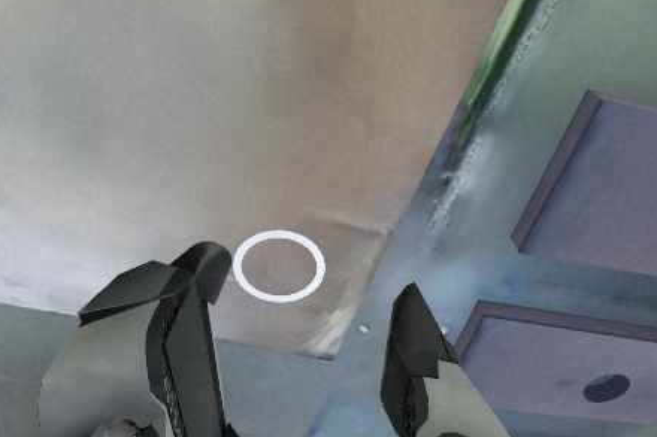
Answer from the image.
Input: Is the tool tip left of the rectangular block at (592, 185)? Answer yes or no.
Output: Yes.
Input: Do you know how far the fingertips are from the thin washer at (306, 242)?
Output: 1.9 cm.
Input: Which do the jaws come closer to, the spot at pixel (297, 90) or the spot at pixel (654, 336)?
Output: The spot at pixel (297, 90).
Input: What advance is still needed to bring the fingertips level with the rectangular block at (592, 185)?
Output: 2.9 cm.
